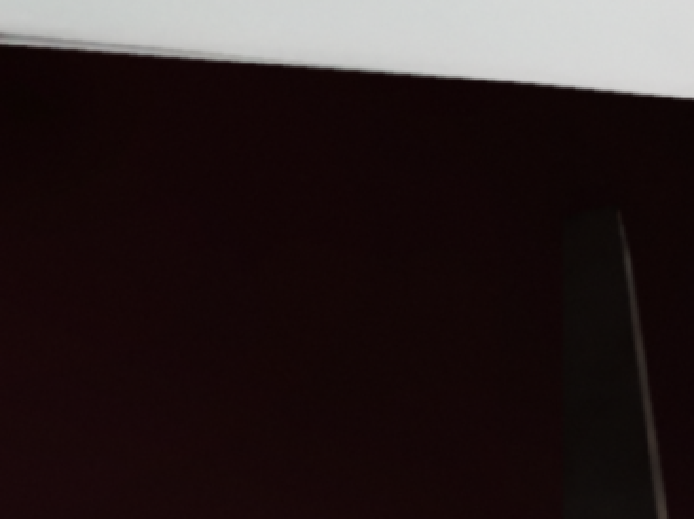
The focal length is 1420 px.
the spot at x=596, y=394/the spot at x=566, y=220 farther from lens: the spot at x=566, y=220
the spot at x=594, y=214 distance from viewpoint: 106.3 centimeters
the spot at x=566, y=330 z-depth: 85.4 centimeters
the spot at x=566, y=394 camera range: 76.2 centimeters
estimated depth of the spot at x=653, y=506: 61.9 centimeters
